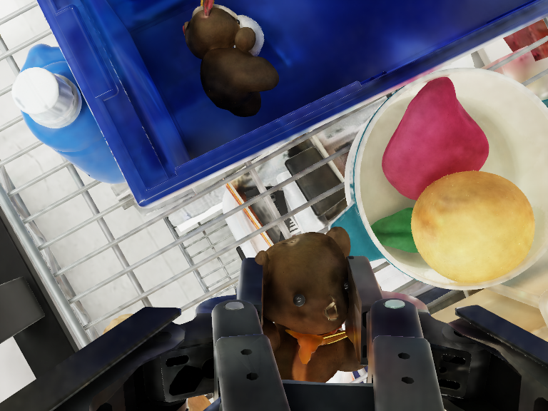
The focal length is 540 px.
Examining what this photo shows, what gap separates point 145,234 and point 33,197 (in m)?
0.230

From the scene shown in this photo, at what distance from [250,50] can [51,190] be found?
854 mm

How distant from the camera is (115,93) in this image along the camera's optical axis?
0.714 ft

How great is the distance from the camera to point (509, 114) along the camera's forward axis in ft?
1.102

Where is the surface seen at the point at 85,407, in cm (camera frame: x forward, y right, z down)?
(10.7, -3.8, 4.0)

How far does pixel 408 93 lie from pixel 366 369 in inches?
19.19

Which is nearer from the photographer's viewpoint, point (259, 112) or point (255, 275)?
point (255, 275)

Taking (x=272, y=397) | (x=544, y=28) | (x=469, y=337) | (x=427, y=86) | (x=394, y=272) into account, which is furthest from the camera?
(x=544, y=28)

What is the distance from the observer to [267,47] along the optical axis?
351 millimetres

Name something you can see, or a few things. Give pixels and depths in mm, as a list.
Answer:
- dark pink toy vegetable (424,155): 309 mm
- yellow-orange toy fruit (485,220): 280 mm
- brown plush toy (234,73): 305 mm

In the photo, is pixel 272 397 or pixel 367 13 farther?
pixel 367 13

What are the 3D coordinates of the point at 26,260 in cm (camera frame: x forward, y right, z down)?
(97.6, -44.9, 9.9)

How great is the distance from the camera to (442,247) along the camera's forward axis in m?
0.292

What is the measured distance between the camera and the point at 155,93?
320 millimetres

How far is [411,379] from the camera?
4.14 inches

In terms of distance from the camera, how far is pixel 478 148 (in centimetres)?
31.4

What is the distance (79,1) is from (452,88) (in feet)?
0.661

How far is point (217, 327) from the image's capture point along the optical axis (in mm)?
132
